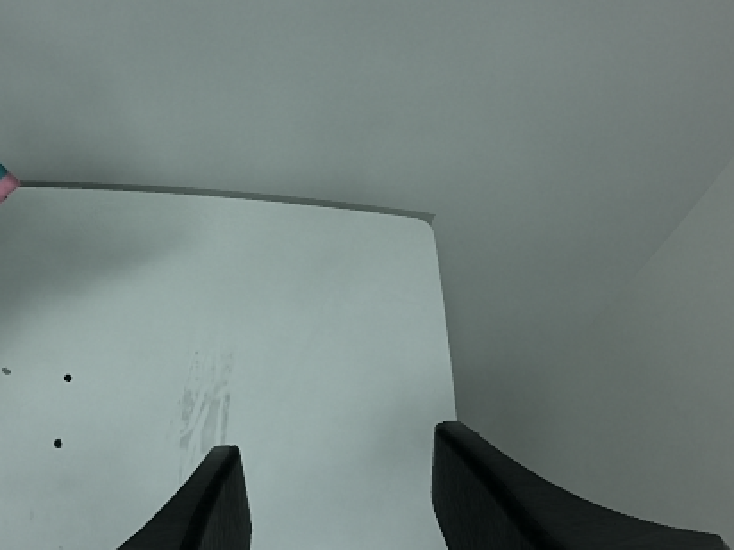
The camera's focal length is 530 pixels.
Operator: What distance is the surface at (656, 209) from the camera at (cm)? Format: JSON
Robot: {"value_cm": 69.0}
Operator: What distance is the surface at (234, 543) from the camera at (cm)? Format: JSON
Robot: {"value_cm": 8.9}
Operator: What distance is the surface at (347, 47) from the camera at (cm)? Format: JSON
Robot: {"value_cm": 50.2}
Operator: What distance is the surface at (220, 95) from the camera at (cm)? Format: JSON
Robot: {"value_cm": 53.7}
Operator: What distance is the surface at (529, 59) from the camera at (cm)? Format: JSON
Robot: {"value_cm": 51.4}
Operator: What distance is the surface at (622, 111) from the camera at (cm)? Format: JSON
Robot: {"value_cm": 56.2}
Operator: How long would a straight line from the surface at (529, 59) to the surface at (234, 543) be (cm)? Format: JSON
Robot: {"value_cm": 54.4}
